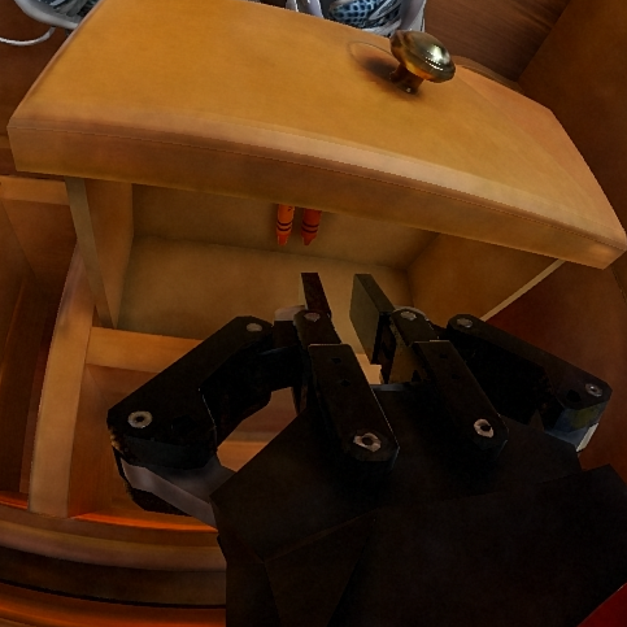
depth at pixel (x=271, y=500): 68 millimeters
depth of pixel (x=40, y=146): 70 millimeters
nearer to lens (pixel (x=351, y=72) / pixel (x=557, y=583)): Pixel (x=557, y=583)
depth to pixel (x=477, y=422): 80 millimeters
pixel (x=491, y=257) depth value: 193 millimeters
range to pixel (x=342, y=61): 106 millimeters
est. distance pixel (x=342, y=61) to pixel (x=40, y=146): 88 millimeters
